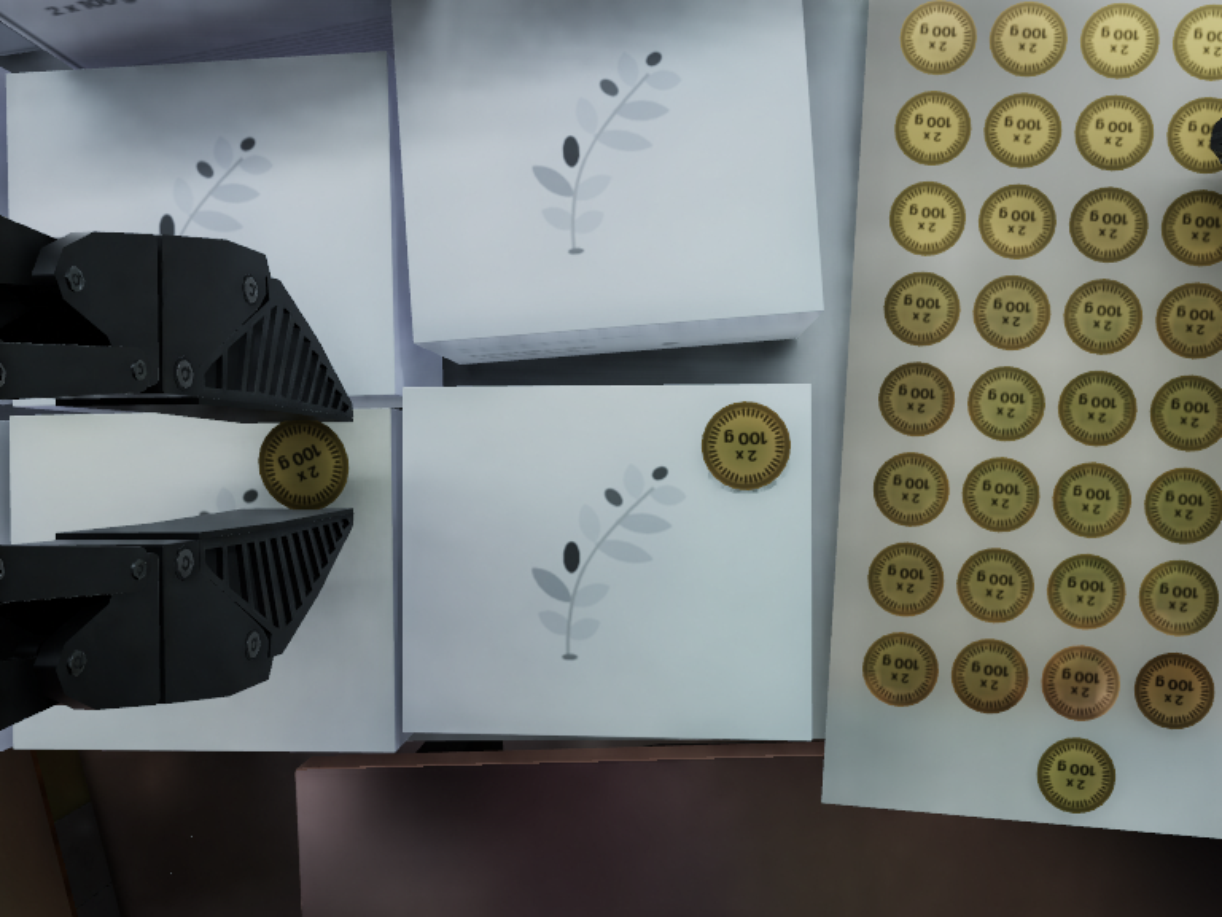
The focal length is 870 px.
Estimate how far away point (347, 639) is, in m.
0.221
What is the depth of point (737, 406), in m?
0.213
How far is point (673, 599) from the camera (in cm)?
21.5
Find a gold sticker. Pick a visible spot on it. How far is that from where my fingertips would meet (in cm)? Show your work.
Where the fingertips would meet: at (295, 465), depth ≈ 20.4 cm
Gold sticker: at (309, 476), depth ≈ 20.0 cm
Ahead = object depth - fingertip depth = 20.0 - 20.4 = -0.4 cm
Right of the fingertips ≈ 0.5 cm
Down from the fingertips ≈ 0.3 cm
Straight-line distance = sqrt(ahead^2 + right^2 + down^2) = sqrt((-0.4)^2 + 0.5^2 + 0.3^2) = 0.7 cm
